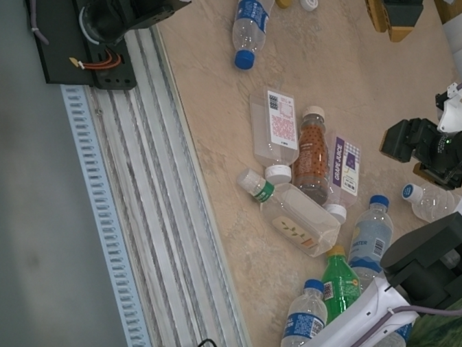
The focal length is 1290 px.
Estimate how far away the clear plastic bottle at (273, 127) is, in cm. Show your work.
Real size ≈ 7.1 cm
Endpoints: (252, 129), (296, 126)
Apparent size = sqrt((296 - 252)^2 + (129 - 126)^2) = 44 px
Depth = focal length * real size / apparent size = 1290 * 7.1 / 44 = 208.2 cm
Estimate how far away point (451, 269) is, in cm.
162.1
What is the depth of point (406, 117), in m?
2.292
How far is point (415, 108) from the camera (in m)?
2.317
